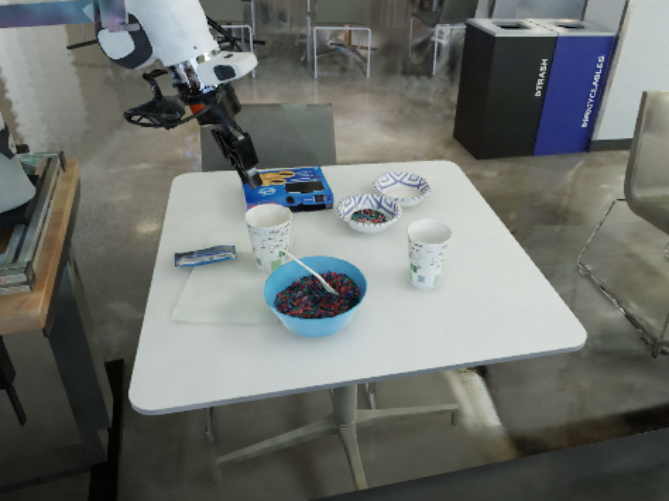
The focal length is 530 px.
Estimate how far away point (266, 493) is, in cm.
144.9
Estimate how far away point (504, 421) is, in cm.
170.7
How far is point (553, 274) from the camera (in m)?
2.42
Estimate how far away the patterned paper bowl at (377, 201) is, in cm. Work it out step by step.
Physical size ≈ 14.5 cm
Edges: (337, 213), (401, 213)
Size in the image = 401 - 337 = 64 px
Depth = focal length × physical size / size in the image = 530 × 14.5 / 64 = 120.1 cm
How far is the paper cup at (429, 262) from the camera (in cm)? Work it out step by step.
Physical size ≈ 13.4 cm
Edges: (429, 218), (429, 287)
Size in the image = 287 - 218 = 69 px
Depth = focal length × physical size / size in the image = 530 × 13.4 / 69 = 102.9 cm
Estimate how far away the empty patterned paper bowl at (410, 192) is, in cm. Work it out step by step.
Physical size ≈ 14.4 cm
Edges: (374, 189), (431, 189)
Size in the image = 431 - 374 = 57 px
Depth = focal length × physical size / size in the image = 530 × 14.4 / 57 = 133.9 cm
